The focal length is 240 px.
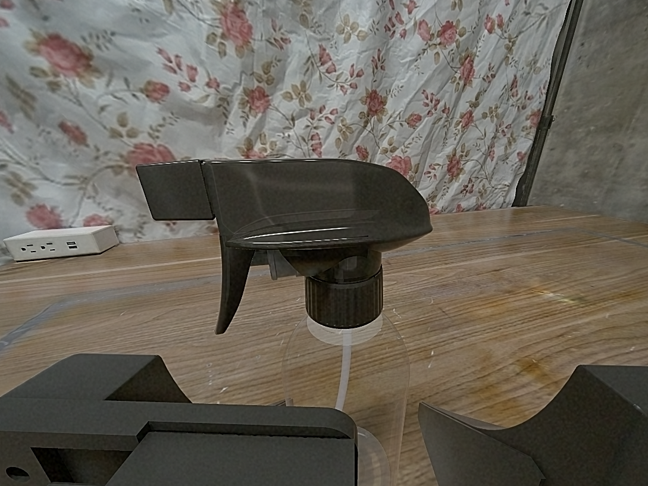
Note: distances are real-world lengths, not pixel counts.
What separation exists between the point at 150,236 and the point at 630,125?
1.307 m

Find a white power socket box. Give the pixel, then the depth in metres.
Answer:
[96,235], 0.550 metres

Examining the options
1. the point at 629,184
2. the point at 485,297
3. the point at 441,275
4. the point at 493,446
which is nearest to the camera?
the point at 493,446

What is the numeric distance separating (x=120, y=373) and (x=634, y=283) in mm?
569

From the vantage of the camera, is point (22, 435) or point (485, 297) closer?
point (22, 435)

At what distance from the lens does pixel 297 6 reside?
0.530 m

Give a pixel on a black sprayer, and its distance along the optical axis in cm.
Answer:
(358, 220), 7.9 cm

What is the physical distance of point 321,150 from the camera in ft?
2.062

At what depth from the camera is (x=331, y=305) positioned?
83 millimetres

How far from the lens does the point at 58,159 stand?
0.550m

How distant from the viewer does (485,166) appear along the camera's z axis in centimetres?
76.2

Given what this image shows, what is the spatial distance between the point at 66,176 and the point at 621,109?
1.387 metres

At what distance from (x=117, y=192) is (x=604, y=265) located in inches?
38.04

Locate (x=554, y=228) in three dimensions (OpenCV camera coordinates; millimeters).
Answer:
(601, -33, 563)

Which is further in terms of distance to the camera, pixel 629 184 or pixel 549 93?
pixel 549 93

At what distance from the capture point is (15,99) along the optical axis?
496 mm

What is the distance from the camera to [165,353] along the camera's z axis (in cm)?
25.5

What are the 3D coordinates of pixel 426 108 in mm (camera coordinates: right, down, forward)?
(291, -360, 655)

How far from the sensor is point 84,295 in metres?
0.386
